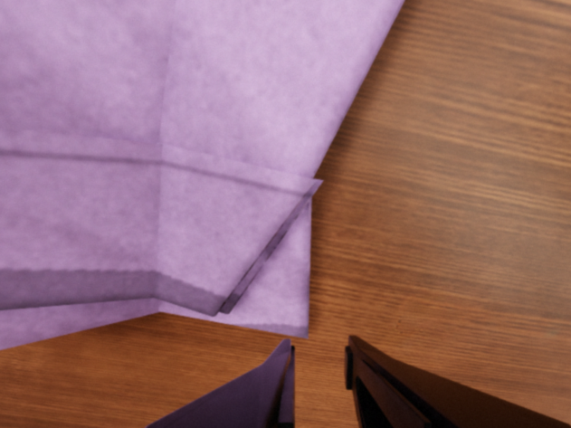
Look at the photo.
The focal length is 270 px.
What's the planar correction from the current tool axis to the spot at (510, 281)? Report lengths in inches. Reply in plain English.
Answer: Move 3.9 in to the right and 0.7 in up.
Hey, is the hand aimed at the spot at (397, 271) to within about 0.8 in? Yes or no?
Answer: no
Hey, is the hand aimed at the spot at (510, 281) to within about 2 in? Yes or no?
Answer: no
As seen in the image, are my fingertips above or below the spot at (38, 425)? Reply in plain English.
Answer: The fingertips appear above the spot at (38, 425) in the image.
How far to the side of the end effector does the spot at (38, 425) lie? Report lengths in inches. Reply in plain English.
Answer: Approximately 7.2 in to the left.
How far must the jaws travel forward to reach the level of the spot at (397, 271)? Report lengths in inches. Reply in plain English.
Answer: 1.0 in more.
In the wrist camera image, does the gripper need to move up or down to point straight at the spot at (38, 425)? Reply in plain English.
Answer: Go down.
